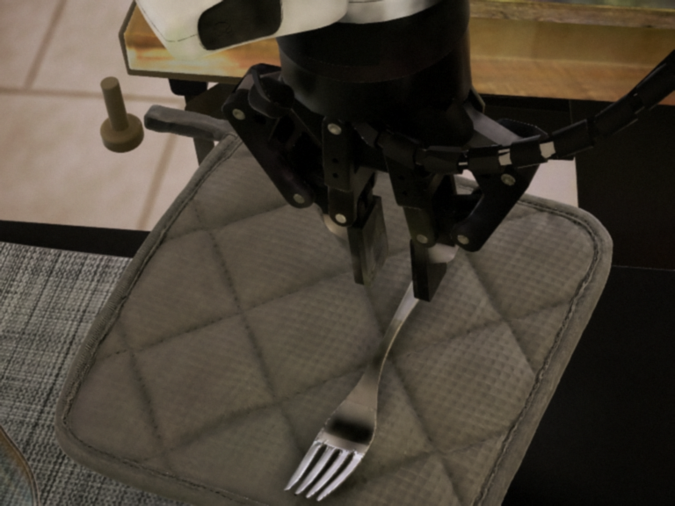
The 3D distance between the silver fork at (343,430) and point (134,379) comes to 4 inches.
Seen from the camera, the silver fork at (343,430) lies at a depth of 37 inches.
From the viewpoint of this photo, point (438,319) is 39 inches away.
Point (434,343) is at a depth of 38 inches.
The distance of point (381,408) from point (237,335) is about 3 inches.
The actual distance between point (434,343) and point (351,103) is close to 7 inches.
Point (237,335) appears at a camera distance of 39 inches.
Seen from the camera, point (381,408) lies at a depth of 38 inches.
